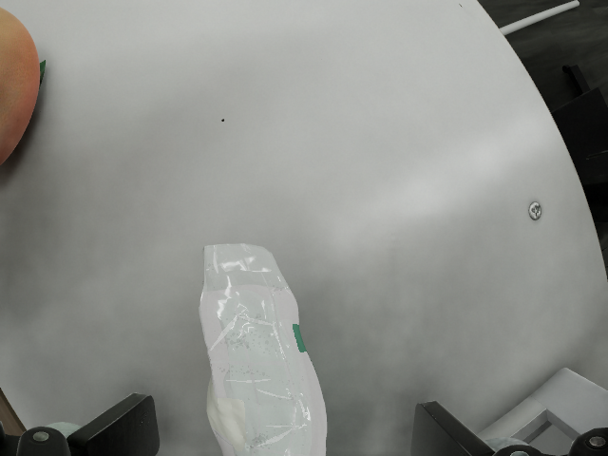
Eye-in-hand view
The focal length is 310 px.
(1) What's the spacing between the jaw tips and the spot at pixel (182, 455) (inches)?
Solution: 1.9 in
